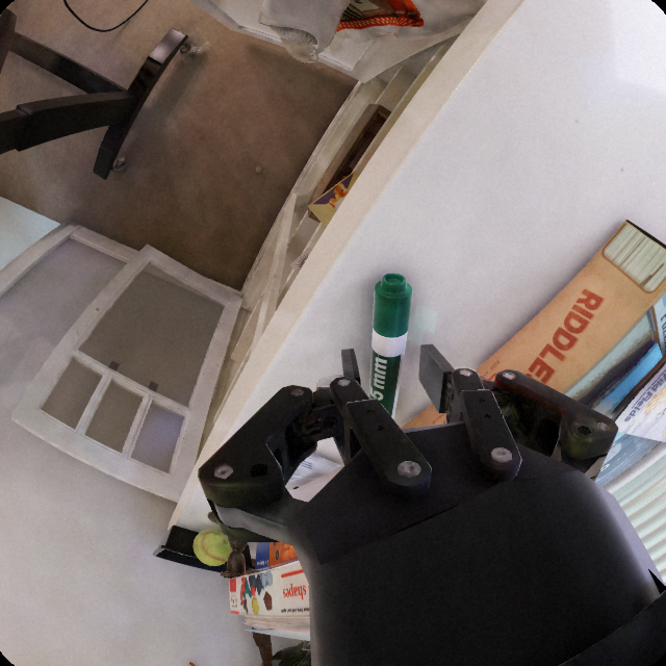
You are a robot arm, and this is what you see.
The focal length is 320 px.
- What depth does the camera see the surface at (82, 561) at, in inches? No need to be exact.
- Approx. 17 in.
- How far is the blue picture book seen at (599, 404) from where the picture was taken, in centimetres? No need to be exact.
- Approx. 14 cm.
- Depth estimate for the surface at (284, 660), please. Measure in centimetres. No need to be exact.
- Approx. 43 cm.
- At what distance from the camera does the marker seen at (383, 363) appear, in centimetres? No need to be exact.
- Approx. 16 cm.
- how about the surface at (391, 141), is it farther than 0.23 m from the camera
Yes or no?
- No.
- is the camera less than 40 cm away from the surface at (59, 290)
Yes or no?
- No.
